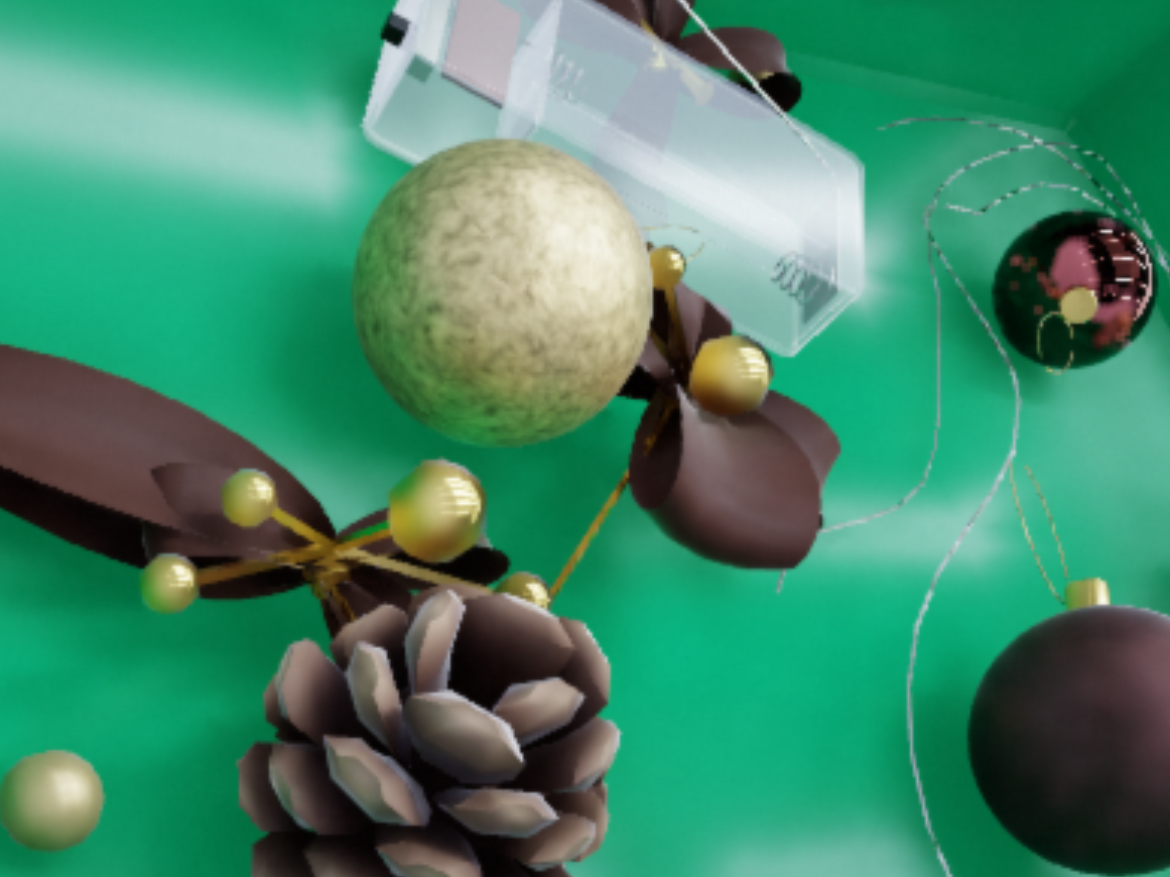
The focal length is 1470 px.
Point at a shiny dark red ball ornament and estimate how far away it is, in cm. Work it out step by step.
Position in the image: (1080, 264)
Edges: (1019, 233), (1130, 344)
Size in pixels = sqrt((1130 - 1019)**2 + (344 - 233)**2) = 157 px
True size ~ 3.0 cm
Depth = focal length * true size / size in pixels = 1470 * 3.0 / 157 = 28.1 cm
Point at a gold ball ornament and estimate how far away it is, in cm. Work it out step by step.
Position in the image: (473, 267)
Edges: (434, 428), (571, 154)
Size in pixels = sqrt((571 - 434)**2 + (428 - 154)**2) = 306 px
True size ~ 3.6 cm
Depth = focal length * true size / size in pixels = 1470 * 3.6 / 306 = 17.3 cm
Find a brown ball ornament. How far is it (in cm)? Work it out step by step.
Position in the image: (1059, 766)
Edges: (1060, 864), (1167, 617)
Size in pixels = sqrt((1167 - 1060)**2 + (864 - 617)**2) = 269 px
True size ~ 3.8 cm
Depth = focal length * true size / size in pixels = 1470 * 3.8 / 269 = 20.8 cm
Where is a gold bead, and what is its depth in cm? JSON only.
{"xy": [49, 811], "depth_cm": 13.7}
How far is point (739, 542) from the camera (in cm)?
17.6
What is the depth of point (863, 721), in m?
0.220
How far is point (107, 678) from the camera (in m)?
0.155
